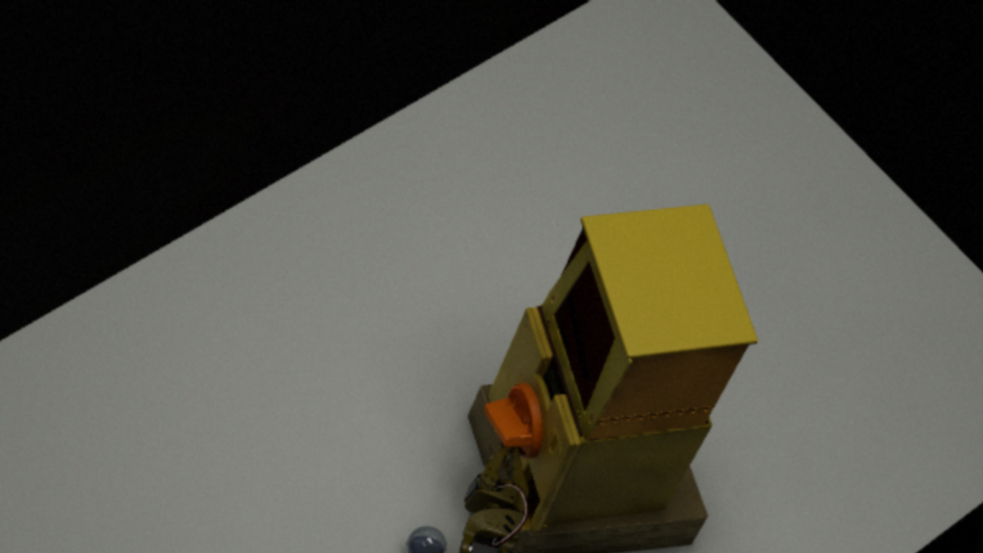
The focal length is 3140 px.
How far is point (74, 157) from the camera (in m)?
4.941
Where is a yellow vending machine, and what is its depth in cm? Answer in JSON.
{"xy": [573, 396], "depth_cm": 366.1}
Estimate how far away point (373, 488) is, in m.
3.864
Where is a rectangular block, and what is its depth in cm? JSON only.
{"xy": [648, 530], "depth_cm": 386.2}
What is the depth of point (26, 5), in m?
5.078
